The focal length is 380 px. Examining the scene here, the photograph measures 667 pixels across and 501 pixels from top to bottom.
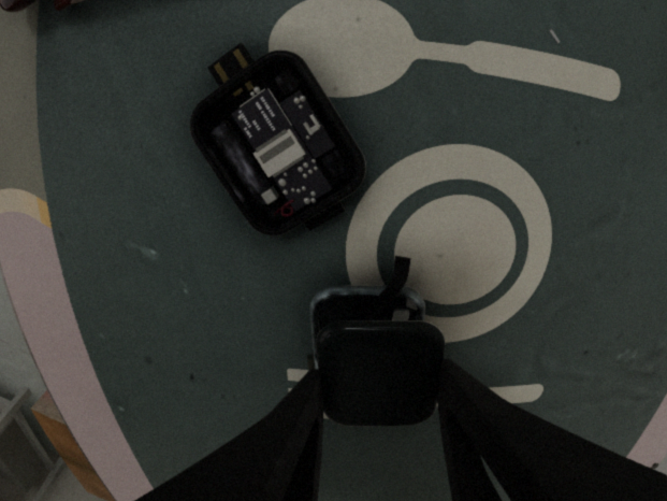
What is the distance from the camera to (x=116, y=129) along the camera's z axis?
11.3 centimetres

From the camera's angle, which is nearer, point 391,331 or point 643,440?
point 391,331

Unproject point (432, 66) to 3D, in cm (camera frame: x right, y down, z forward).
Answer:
(2.8, -5.4, 10.0)

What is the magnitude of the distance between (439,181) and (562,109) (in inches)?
1.90

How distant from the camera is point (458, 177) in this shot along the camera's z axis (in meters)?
0.113

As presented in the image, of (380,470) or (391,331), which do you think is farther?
(380,470)

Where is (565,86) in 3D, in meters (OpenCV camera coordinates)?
(0.073, -0.052, 0.097)

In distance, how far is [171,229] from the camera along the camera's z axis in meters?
0.126

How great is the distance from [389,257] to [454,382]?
50mm

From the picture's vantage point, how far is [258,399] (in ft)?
0.508

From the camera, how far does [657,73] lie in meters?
0.090

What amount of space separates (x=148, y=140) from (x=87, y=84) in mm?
34

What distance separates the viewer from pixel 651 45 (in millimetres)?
86

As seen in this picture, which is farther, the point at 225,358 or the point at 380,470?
the point at 380,470

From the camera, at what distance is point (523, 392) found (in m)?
0.146

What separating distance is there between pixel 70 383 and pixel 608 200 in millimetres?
266

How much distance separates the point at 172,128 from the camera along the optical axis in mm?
112
